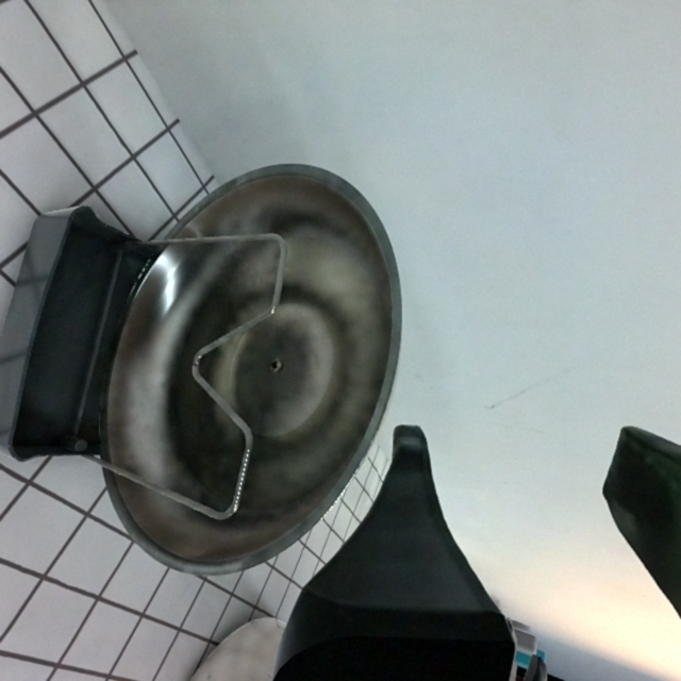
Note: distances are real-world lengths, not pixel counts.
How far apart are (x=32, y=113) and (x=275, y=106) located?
0.142 meters

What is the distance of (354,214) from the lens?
0.751 ft

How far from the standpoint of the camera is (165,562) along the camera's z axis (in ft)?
0.689

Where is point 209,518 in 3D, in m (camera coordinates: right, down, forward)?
(-0.072, 0.098, 0.242)

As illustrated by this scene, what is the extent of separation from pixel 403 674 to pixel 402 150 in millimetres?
292

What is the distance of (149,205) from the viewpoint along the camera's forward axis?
317mm

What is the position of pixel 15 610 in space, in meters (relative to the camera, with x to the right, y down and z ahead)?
(-0.189, 0.157, 0.255)

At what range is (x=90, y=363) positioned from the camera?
27.9 cm

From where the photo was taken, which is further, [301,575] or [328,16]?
[301,575]

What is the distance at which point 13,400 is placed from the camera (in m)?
0.219

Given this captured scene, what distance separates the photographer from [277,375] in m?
0.269

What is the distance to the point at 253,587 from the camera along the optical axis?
1.459ft

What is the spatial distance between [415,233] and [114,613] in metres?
0.352

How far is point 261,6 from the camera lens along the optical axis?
9.83 inches

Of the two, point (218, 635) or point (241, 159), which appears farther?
point (218, 635)

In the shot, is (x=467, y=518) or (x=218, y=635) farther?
(x=467, y=518)

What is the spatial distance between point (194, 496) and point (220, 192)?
0.605ft

